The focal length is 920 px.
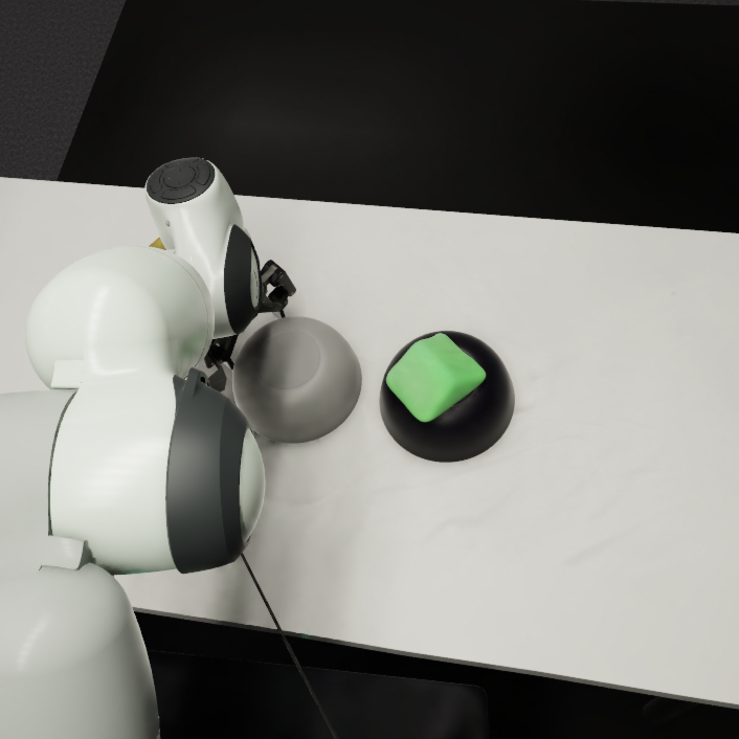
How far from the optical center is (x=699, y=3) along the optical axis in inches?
93.53

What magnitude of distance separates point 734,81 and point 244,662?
1.914m

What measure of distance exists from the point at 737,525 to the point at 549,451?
0.226 metres

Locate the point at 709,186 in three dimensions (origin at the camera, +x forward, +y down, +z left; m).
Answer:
(2.129, -0.422, -0.785)

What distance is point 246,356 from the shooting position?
114.6cm

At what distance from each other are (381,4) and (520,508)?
71.84 inches

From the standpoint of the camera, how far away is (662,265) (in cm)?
121.1

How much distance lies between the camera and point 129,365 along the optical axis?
564 mm

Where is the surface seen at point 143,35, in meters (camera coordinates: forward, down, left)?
(2.546, -0.927, 0.625)

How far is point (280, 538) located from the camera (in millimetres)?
1108

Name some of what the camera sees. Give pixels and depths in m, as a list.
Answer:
- green rounded square block (434, 364): 1.051 m

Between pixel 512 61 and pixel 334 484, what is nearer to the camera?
pixel 334 484

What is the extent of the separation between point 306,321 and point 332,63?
1467 mm

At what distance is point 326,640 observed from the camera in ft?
3.500

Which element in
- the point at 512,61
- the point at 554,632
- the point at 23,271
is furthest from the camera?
the point at 512,61

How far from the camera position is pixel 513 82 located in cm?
232.8

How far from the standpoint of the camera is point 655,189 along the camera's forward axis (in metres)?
2.142

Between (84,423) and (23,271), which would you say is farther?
(23,271)
